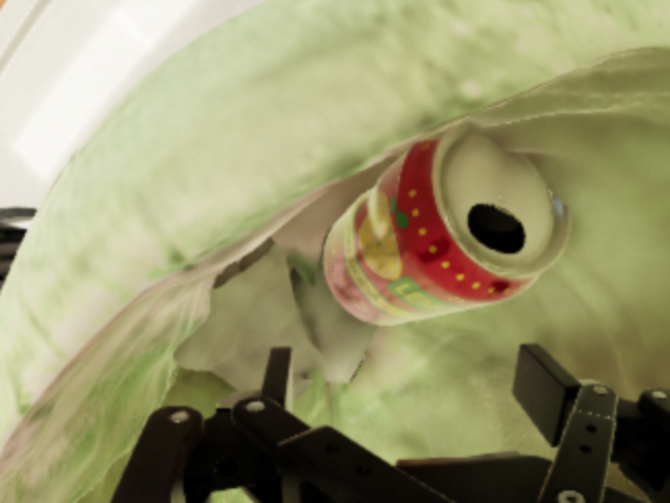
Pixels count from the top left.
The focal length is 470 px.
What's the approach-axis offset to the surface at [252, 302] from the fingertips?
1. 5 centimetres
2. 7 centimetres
2
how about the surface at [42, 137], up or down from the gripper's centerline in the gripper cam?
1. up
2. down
1
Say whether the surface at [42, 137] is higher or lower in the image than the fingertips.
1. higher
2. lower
1
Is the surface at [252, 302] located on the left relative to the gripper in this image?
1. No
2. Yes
2
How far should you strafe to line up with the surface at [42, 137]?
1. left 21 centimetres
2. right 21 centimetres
1
